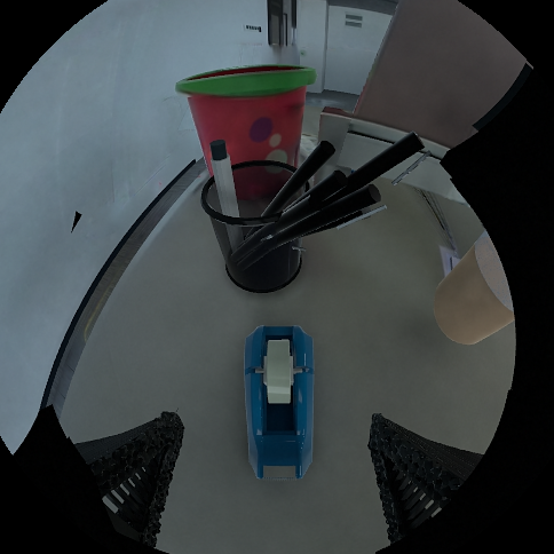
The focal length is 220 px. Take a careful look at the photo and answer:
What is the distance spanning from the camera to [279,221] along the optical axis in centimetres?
14.7

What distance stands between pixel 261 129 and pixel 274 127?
0.016 m

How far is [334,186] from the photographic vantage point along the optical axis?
0.349 feet

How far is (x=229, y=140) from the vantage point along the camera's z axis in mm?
229

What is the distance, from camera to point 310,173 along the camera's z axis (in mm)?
125

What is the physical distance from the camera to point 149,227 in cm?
138.8

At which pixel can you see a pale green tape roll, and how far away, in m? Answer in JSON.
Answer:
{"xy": [275, 366], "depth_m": 0.127}

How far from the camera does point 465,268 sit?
0.374ft

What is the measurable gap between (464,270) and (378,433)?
0.117 m

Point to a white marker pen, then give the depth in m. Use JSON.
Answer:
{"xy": [228, 186], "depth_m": 0.169}

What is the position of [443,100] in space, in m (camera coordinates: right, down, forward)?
(0.158, -0.169, 0.123)

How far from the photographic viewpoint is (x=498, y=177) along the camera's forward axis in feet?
0.031

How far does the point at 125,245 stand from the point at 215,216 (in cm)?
154.9

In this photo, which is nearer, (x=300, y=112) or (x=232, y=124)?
(x=232, y=124)

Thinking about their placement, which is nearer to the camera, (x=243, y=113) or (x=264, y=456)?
(x=264, y=456)

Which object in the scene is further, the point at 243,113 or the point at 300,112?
the point at 300,112

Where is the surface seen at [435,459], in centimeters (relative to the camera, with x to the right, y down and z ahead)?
(4.5, 5.3, 3.8)

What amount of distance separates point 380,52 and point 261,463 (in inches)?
13.21

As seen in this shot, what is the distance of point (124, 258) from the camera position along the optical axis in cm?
124.5
